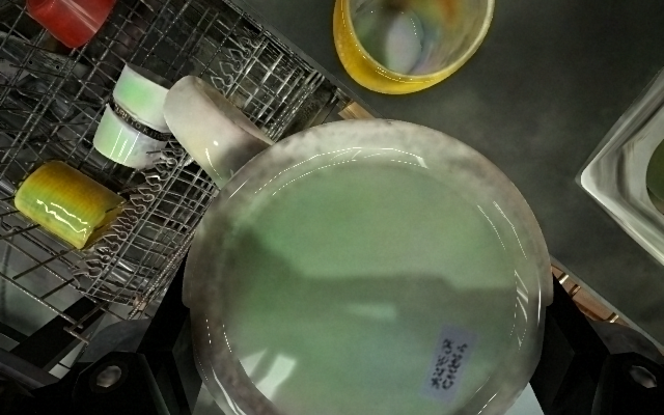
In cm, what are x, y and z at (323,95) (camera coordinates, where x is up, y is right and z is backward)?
(26.0, -2.1, -92.4)

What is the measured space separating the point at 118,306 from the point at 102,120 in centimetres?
94.0

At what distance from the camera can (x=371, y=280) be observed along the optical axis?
0.087 metres

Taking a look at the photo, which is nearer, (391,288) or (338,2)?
(391,288)

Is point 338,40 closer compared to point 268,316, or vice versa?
point 268,316

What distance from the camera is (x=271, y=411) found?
0.296 ft

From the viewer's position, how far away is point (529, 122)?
339 millimetres

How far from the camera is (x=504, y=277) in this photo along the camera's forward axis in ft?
0.285

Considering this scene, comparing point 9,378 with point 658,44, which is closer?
point 658,44

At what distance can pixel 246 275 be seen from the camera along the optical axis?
8.6cm

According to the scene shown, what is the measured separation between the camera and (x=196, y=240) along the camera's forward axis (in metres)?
0.083

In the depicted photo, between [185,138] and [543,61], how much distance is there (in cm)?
33.2

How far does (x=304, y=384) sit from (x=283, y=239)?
3.4cm

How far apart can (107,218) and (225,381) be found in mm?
590

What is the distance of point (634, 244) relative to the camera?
364 mm

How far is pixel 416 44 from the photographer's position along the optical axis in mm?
315

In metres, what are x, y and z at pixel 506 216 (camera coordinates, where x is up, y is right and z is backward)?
(-0.002, 0.037, -0.083)

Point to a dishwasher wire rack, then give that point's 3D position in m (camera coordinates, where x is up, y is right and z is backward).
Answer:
(92, 92), at (0.160, -0.335, -0.554)
